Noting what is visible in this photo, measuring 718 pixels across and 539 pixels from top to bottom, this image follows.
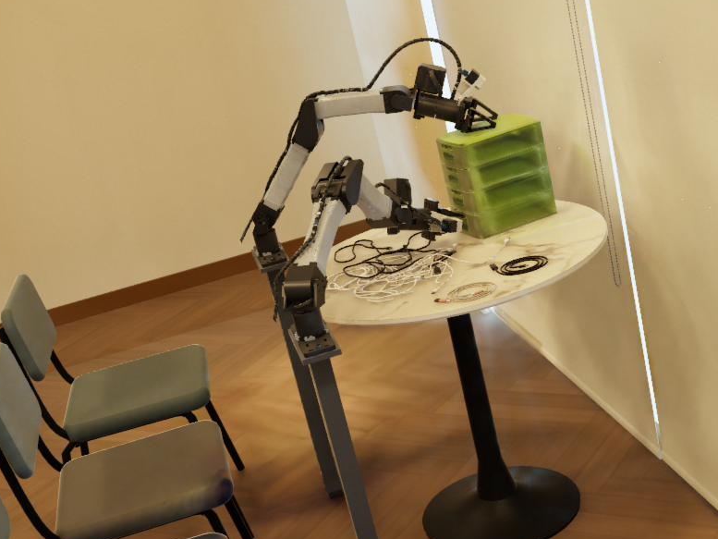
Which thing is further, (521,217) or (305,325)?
(521,217)

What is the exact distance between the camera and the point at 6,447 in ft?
8.298

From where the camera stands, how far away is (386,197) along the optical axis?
2853 mm

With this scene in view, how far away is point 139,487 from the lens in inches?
108.16

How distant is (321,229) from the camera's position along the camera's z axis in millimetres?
2595

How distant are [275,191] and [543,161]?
27.81 inches

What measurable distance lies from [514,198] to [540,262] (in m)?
0.307

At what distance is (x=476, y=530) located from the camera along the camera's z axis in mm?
3073

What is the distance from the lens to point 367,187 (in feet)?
9.107

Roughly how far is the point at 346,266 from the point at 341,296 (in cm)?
17.4

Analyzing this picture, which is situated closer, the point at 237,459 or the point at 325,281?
the point at 325,281

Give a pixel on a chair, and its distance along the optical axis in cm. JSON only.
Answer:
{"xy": [127, 395], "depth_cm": 332.1}

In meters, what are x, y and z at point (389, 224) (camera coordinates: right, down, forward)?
(0.074, -0.110, 2.878)

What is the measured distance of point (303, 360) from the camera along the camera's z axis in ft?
8.057

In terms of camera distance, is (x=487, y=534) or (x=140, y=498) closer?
(x=140, y=498)

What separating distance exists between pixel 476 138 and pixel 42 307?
1398 mm

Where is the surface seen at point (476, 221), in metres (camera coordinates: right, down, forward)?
(0.294, -0.120, 2.970)

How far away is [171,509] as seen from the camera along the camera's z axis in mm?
2643
